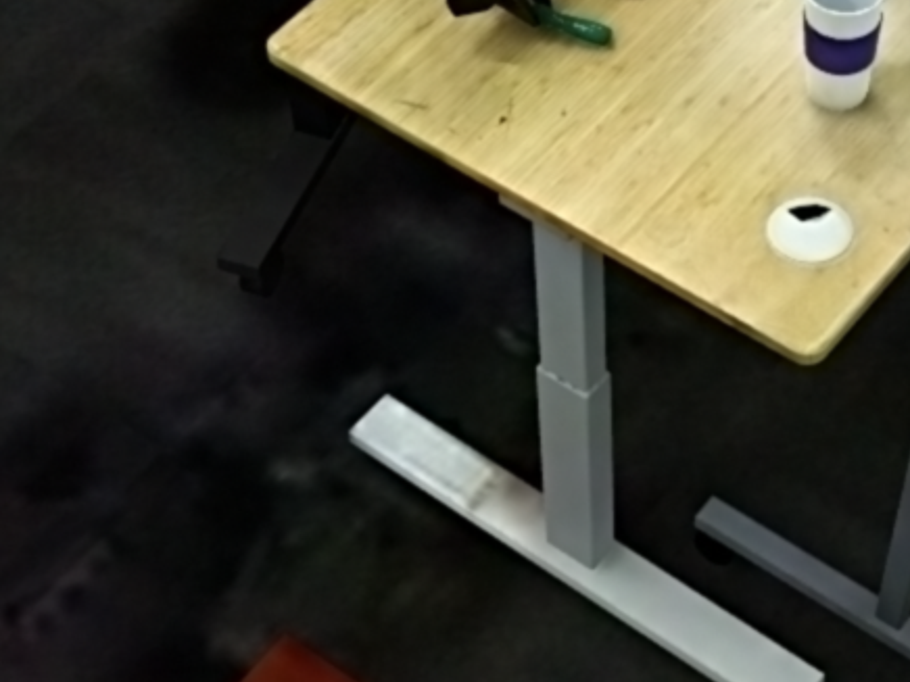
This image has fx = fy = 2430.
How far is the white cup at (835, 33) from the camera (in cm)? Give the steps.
Actual span ≈ 8.0 cm
Opposite edges: (803, 33), (878, 33)
Apparent span = 878 - 803 = 75 px
Depth = focal length · actual span / apparent span = 2430 · 8.0 / 75 = 259.2 cm
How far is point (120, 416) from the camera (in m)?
3.461
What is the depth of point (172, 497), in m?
3.367
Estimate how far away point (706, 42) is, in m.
2.772
